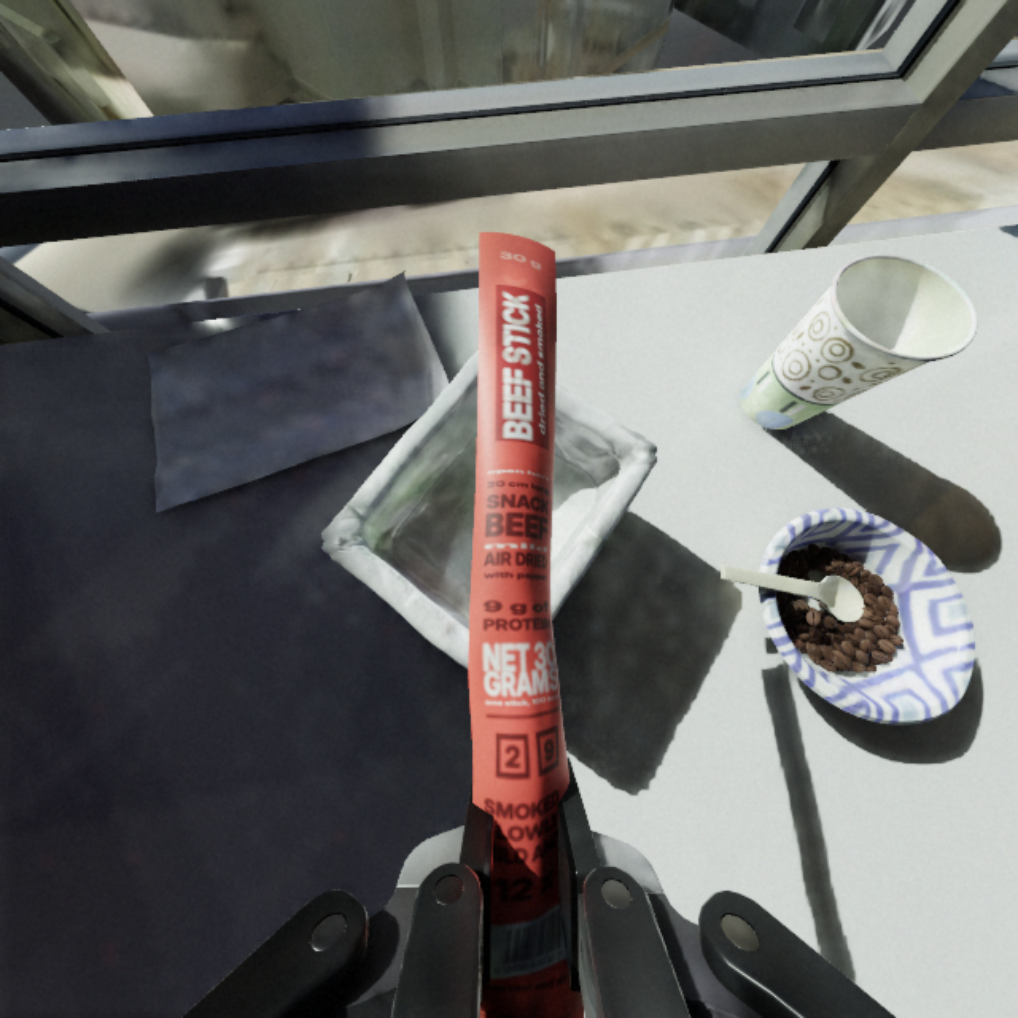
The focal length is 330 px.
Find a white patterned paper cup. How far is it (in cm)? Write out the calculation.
Location: (842, 330)
Edges: (828, 289), (871, 388)
Span in pixels = sqrt((871 - 828)**2 + (388 - 289)**2) = 108 px
True span ~ 7.8 cm
Depth = focal length * true span / span in pixels = 330 * 7.8 / 108 = 23.8 cm
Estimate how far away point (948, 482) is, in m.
0.308
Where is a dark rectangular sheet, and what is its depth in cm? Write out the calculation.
Location: (388, 352)
Edges: (154, 432), (432, 342)
Span in pixels = sqrt((432 - 154)**2 + (432 - 342)**2) = 292 px
True span ~ 27.9 cm
Depth = focal length * true span / span in pixels = 330 * 27.9 / 292 = 31.5 cm
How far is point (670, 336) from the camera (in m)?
0.353
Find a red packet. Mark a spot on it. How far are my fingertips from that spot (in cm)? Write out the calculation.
Where the fingertips would meet: at (522, 786), depth ~ 10.3 cm
Red packet: at (520, 762), depth ~ 8.1 cm
Forward = object depth - fingertip depth = 8.1 - 10.3 = -2.2 cm
Right of the fingertips ~ -0.1 cm
Down from the fingertips ~ -2.5 cm
Straight-line distance = sqrt(forward**2 + right**2 + down**2) = sqrt((-2.2)**2 + (-0.1)**2 + (-2.5)**2) = 3.3 cm
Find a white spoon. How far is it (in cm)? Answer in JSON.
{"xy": [842, 590], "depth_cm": 27.5}
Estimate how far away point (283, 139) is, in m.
0.352
